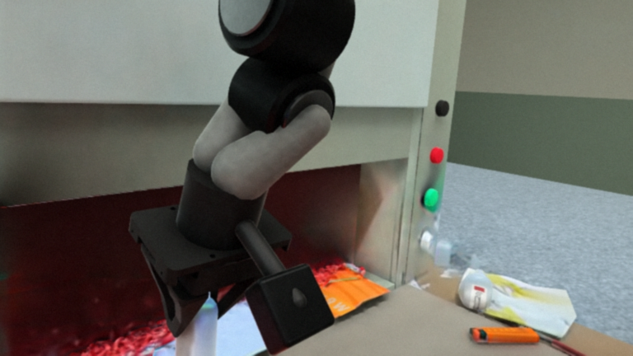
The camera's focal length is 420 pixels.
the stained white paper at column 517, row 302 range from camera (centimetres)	64.1
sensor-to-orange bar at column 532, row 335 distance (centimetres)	53.1
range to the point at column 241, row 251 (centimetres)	29.0
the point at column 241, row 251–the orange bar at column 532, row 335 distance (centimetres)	43.0
